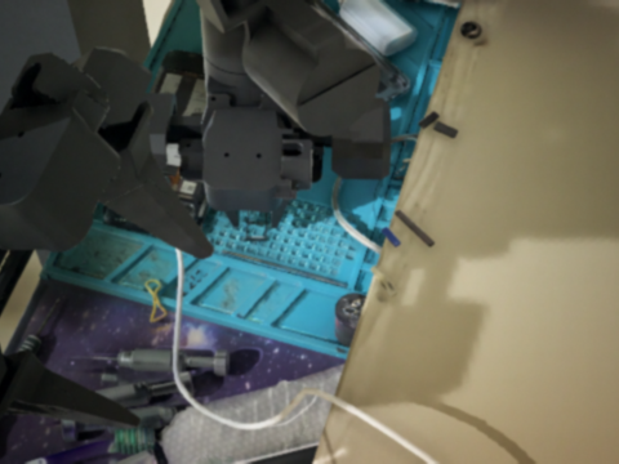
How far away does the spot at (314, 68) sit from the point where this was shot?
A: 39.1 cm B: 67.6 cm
B
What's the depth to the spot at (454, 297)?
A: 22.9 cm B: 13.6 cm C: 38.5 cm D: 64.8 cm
D
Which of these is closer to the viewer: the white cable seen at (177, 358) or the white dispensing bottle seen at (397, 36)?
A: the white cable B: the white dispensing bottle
A
